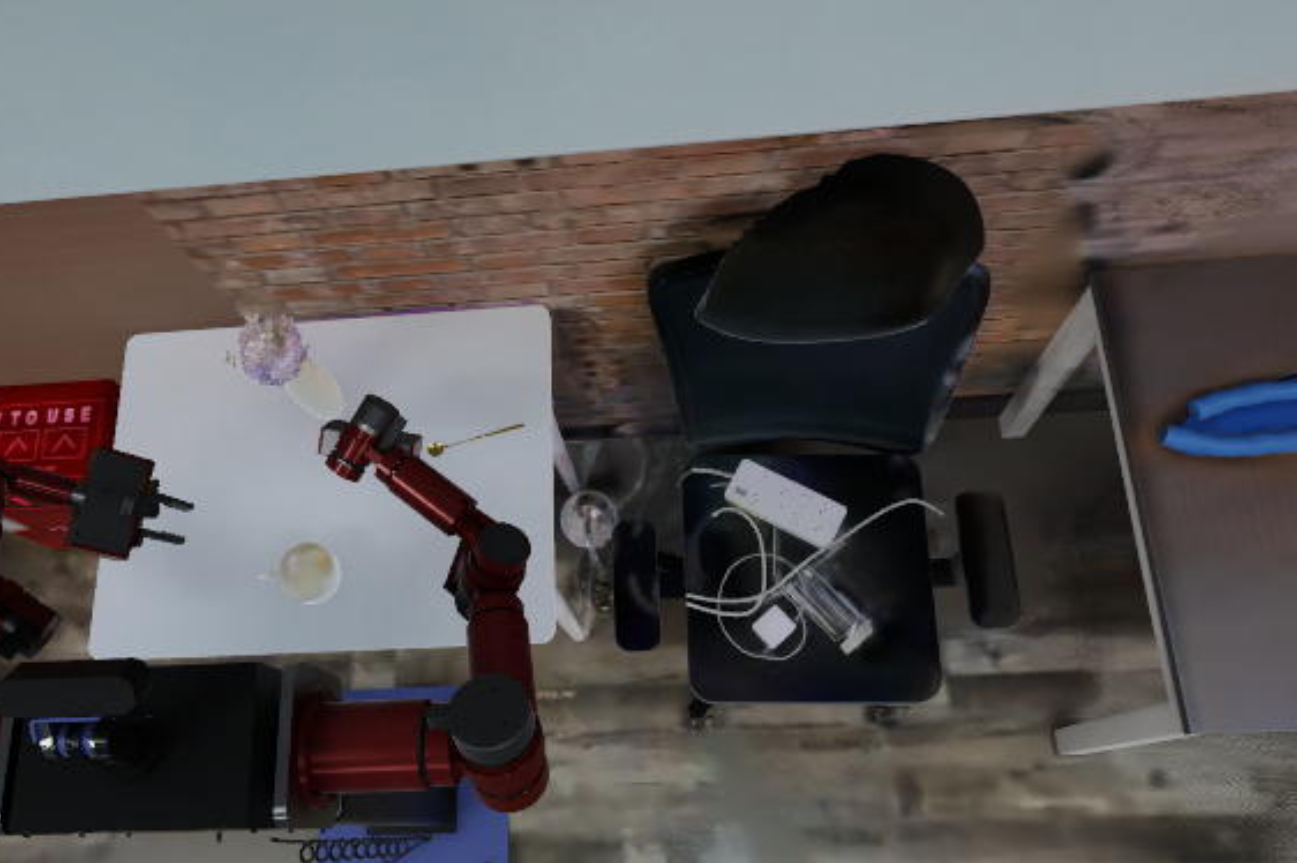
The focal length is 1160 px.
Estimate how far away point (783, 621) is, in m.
2.128
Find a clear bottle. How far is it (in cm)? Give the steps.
Location: (820, 601)
Edges: (791, 573), (851, 633)
Size in the image = sqrt((851 - 791)**2 + (633 - 573)**2) = 85 px
Real size ~ 14.7 cm
Depth = focal length * real size / size in the image = 1160 * 14.7 / 85 = 200.6 cm
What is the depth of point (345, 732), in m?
1.365
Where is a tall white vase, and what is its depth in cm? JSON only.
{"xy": [285, 354], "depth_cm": 178.4}
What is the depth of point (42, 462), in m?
2.374
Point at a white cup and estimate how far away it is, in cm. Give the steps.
Location: (319, 578)
Edges: (284, 595), (329, 549)
Size in the image = sqrt((329 - 284)**2 + (595 - 549)**2) = 64 px
Real size ~ 10.5 cm
Depth = focal length * real size / size in the image = 1160 * 10.5 / 64 = 190.3 cm
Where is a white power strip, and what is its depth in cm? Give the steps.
Location: (769, 497)
Edges: (733, 477), (837, 529)
Size in the image = sqrt((837 - 733)**2 + (529 - 477)**2) = 116 px
Real size ~ 21.7 cm
Depth = focal length * real size / size in the image = 1160 * 21.7 / 116 = 217.0 cm
